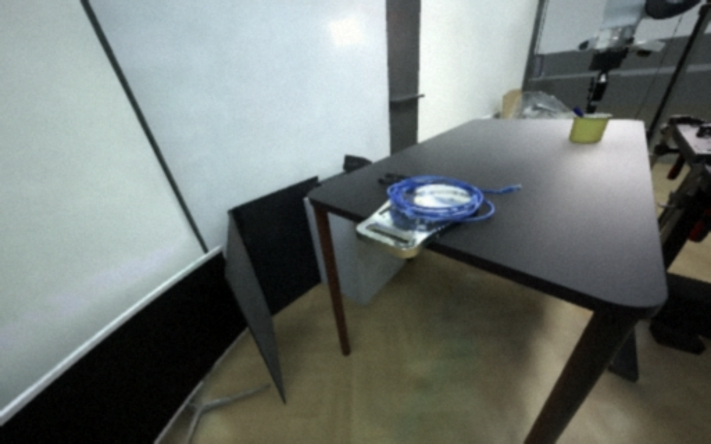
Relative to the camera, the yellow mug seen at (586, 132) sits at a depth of 83 cm.
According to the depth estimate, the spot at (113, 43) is 67 cm from the camera.
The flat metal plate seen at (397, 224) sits 47 cm from the camera.
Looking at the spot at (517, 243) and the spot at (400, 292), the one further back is the spot at (400, 292).
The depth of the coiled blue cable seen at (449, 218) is 44 cm.
